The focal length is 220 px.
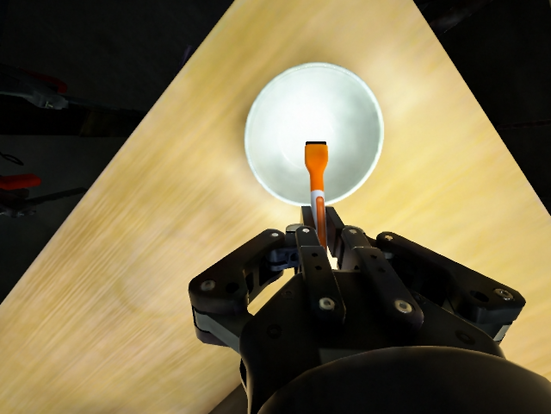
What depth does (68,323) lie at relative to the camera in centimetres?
37.4

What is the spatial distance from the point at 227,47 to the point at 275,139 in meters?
0.11

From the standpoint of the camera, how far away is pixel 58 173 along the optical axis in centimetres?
106.5

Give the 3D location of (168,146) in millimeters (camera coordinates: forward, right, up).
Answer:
(274, -134, 76)

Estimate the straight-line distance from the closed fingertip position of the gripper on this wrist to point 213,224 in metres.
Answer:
0.18

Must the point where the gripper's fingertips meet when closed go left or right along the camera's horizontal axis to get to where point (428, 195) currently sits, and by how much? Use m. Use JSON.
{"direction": "right", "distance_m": 0.162}

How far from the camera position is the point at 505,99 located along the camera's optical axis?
0.88m

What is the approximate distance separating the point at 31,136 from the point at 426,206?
1.55 metres

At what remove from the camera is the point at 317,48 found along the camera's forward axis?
0.772ft

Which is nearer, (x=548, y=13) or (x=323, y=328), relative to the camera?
(x=323, y=328)

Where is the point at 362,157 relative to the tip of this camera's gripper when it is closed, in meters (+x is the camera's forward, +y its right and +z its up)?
(0.055, 0.059, 0.059)

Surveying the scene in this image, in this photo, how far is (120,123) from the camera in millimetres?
648

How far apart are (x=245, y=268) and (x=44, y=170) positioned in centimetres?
148.2

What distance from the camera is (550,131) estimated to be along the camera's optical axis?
90.9cm

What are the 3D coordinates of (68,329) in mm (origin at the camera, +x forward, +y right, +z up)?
(379, -358, -212)

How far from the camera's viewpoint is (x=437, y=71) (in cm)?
23.6

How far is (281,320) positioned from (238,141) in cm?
23.3

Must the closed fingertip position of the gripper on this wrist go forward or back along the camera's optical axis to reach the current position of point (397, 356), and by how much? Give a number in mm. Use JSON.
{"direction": "back", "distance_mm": 133}

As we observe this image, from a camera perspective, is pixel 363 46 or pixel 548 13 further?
pixel 548 13

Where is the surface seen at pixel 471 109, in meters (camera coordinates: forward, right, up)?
(0.246, 0.220, 0.110)

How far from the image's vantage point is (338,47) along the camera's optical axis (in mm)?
234

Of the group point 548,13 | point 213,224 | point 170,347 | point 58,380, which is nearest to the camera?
point 213,224

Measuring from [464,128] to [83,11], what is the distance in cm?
132.2

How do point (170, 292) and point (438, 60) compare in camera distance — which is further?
point (170, 292)

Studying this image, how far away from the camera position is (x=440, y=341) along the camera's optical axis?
0.07m

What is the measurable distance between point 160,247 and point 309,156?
26.2 centimetres

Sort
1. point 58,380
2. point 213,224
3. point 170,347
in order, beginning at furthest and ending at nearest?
point 58,380 → point 170,347 → point 213,224
